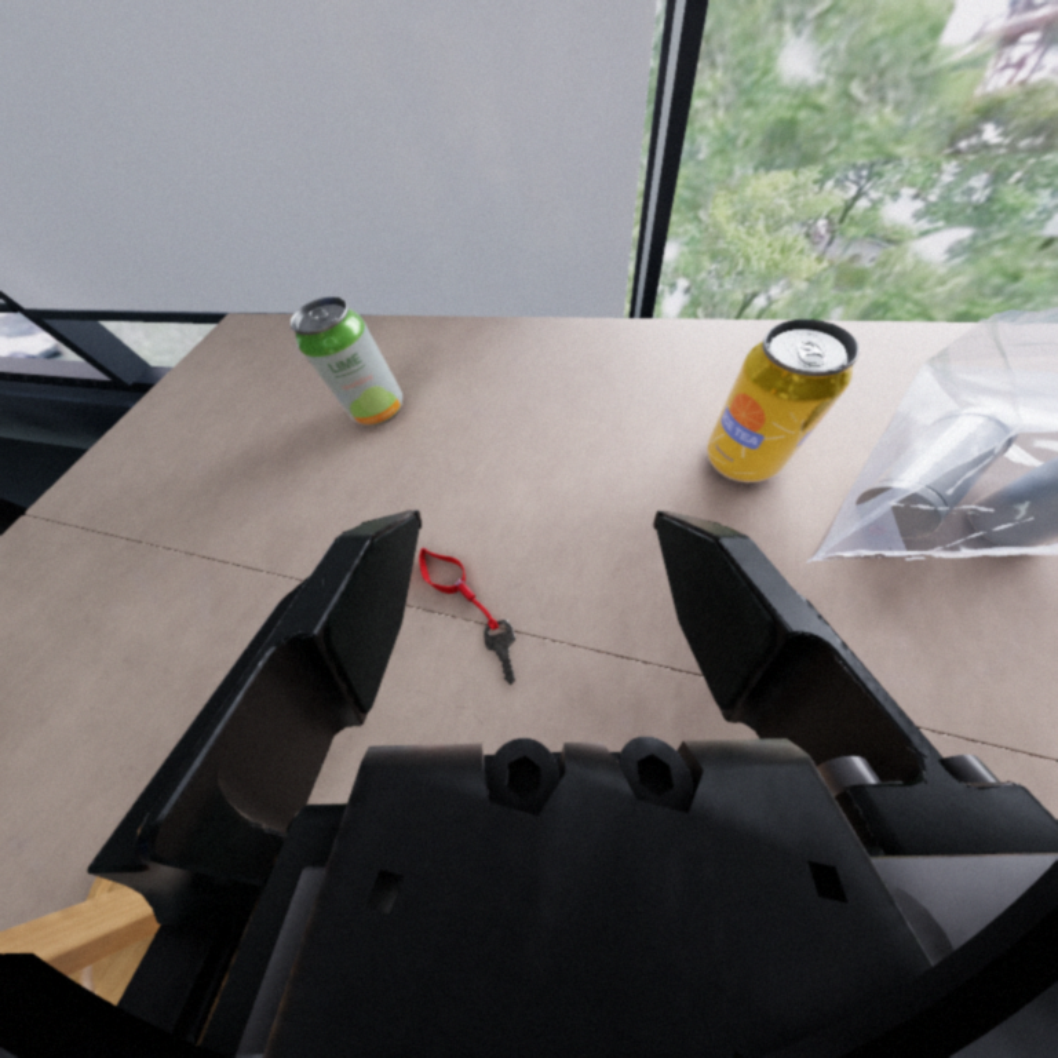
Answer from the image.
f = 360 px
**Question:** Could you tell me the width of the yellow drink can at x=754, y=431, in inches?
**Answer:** 2.7 inches.

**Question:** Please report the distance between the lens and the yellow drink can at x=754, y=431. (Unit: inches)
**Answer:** 10.5 inches.

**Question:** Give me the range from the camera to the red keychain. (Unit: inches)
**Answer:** 11.0 inches.

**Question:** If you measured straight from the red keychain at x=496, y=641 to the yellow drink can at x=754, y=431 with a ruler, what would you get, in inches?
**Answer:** 9.8 inches.

